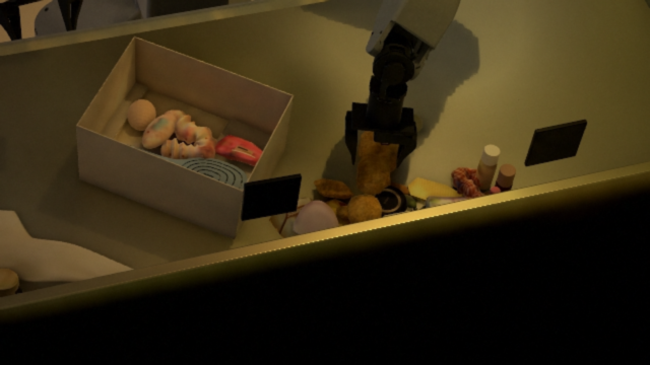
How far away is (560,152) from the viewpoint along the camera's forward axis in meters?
2.53

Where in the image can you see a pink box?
(241, 153)

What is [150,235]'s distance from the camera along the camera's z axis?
2633 mm

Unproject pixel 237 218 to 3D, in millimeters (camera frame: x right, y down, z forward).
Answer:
(-141, 58, 2592)

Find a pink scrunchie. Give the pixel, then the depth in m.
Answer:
(167, 122), 2.702 m

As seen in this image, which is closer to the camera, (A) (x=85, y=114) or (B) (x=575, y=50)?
(A) (x=85, y=114)

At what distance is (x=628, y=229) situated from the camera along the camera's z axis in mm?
3084

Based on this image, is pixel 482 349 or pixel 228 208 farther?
pixel 482 349

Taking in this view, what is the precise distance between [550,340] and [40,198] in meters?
1.01

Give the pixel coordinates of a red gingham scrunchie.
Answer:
[466, 181]

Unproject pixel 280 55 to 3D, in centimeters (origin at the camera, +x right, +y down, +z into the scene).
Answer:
(-7.9, -22.9, 290.3)

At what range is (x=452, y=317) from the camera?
115.08 inches

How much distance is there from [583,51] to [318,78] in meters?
0.50

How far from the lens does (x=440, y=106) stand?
286.1 centimetres

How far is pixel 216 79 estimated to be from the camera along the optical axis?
8.850 ft

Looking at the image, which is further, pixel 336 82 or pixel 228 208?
pixel 336 82

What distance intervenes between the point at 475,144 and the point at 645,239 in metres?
0.47

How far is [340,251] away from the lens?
2579 mm

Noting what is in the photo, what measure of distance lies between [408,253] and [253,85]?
1.241 ft

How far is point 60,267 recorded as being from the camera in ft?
8.32
